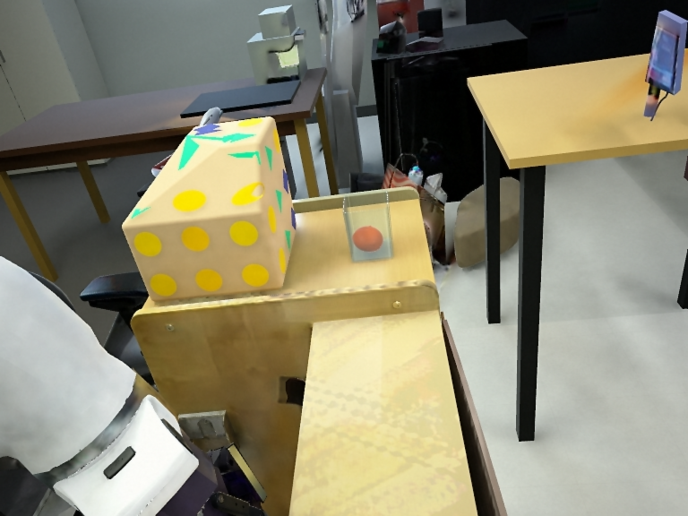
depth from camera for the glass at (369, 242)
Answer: ~0.73 metres
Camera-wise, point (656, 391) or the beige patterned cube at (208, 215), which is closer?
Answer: the beige patterned cube at (208, 215)
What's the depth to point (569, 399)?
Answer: ~1.78 metres
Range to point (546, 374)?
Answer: ~1.88 metres
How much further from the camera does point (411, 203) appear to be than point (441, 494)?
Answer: ~0.42 metres
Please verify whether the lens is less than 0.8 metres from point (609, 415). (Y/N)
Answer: N
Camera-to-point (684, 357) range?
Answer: ~1.85 metres
